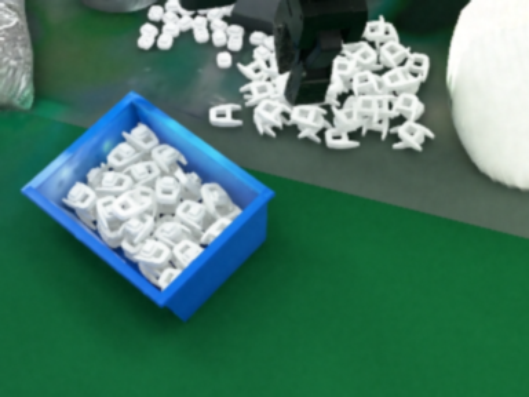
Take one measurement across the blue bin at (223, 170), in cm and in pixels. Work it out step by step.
True size ~ 18.4 cm
Opposite edges: (80, 136), (238, 267)
Apparent size = sqrt((238 - 80)**2 + (267 - 136)**2) = 205 px
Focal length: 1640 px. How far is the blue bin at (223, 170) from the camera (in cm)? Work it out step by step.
Distance from the camera = focal length * true size / apparent size = 1640 * 18.4 / 205 = 147.2 cm
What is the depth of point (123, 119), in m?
1.480
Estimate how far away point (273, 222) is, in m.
1.468
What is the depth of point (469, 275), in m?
1.432
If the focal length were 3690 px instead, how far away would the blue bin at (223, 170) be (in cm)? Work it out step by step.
Distance from the camera = focal length * true size / apparent size = 3690 * 18.4 / 205 = 331.2 cm
